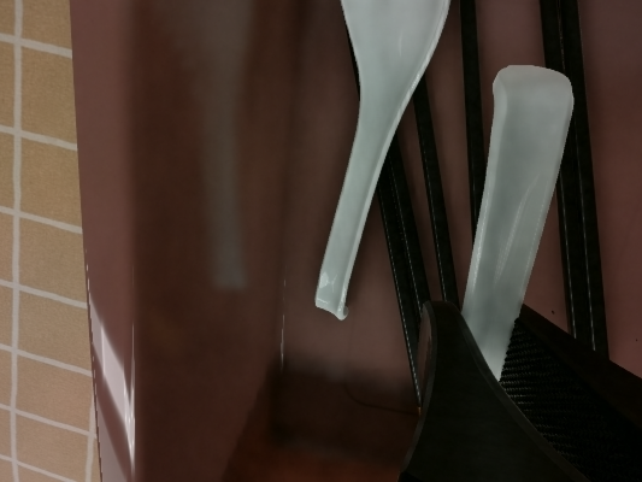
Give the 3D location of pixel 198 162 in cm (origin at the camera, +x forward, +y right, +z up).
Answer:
(12.3, -3.4, 2.2)

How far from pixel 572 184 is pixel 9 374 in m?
0.29

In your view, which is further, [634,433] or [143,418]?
[143,418]

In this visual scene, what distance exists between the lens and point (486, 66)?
0.529 ft

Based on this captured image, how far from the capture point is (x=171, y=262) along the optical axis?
0.12 metres

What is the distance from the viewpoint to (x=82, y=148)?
0.10 metres

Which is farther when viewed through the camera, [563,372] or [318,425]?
[318,425]

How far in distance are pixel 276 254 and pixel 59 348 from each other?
0.448ft

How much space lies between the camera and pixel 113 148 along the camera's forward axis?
9.9 cm

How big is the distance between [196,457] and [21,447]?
0.17 metres

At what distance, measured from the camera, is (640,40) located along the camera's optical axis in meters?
0.15

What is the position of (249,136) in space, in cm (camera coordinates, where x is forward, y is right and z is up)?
(14.6, -2.3, 3.4)

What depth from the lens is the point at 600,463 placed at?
0.08 metres

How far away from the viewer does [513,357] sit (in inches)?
4.22

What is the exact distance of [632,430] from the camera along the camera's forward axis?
6.8 cm

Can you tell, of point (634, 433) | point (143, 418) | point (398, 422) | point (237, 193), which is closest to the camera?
point (634, 433)

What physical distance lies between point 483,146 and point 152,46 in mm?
118
